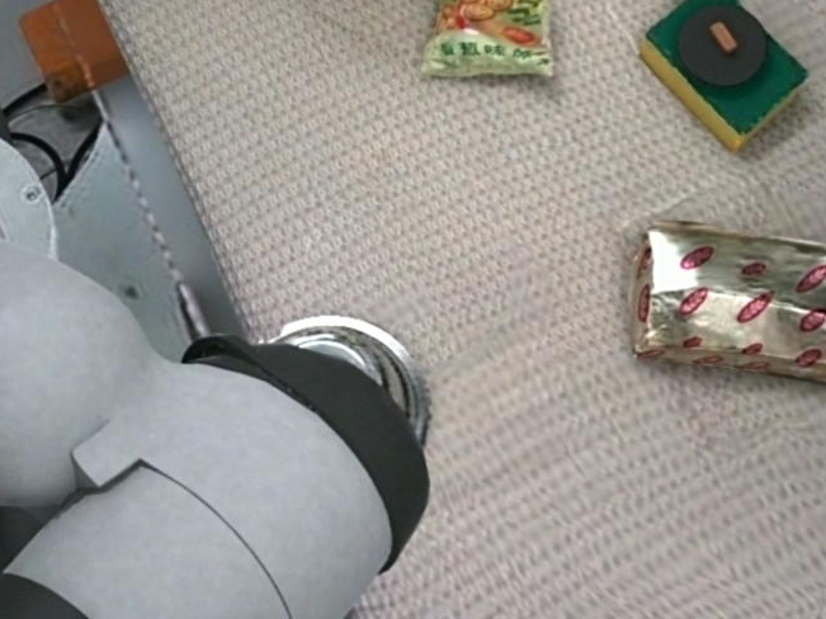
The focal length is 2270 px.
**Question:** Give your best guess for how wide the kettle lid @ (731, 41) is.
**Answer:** 6 centimeters

